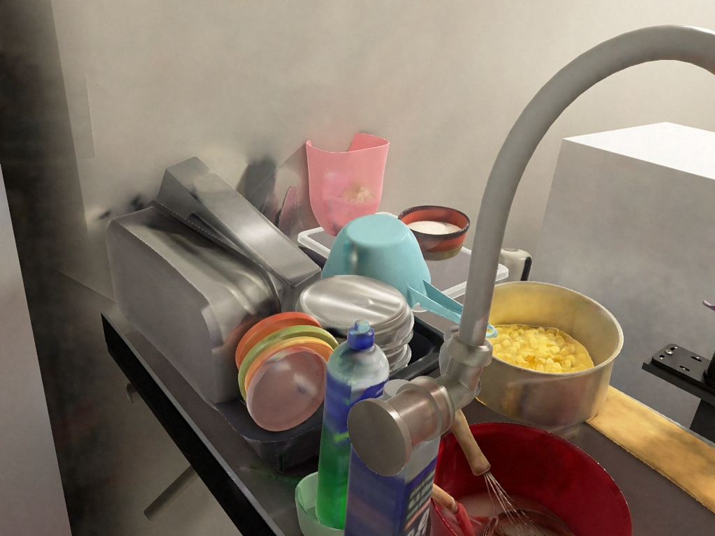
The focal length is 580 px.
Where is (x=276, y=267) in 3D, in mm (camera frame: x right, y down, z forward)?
(-102, 0, 725)

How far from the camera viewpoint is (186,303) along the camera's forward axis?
1.983 feet

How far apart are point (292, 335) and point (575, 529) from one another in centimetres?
41.9

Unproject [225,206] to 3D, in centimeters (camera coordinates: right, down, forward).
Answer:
(-17.5, -8.1, 77.1)

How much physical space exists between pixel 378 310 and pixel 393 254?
14.4 centimetres

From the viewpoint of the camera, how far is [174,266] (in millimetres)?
635

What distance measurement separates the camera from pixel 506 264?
114.9 centimetres

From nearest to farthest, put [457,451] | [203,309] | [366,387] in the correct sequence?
1. [366,387]
2. [203,309]
3. [457,451]

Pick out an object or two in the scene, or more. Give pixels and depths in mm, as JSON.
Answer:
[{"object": "long yellow rectangle", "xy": [695, 469], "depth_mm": 698}, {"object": "pale pink bowl", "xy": [276, 398], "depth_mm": 592}, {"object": "pink container", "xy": [333, 194], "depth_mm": 953}, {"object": "rectangular metal pan", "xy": [291, 266], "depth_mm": 731}]

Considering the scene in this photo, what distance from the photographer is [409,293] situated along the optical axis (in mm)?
813

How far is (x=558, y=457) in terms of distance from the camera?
2.333 feet

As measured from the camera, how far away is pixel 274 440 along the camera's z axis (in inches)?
22.91

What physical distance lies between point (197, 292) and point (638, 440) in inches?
22.64

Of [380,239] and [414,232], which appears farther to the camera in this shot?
[414,232]

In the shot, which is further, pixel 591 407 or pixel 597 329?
pixel 597 329

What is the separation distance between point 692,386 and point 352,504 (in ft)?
1.948

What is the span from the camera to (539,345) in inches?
33.89

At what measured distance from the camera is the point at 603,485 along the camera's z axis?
664 mm
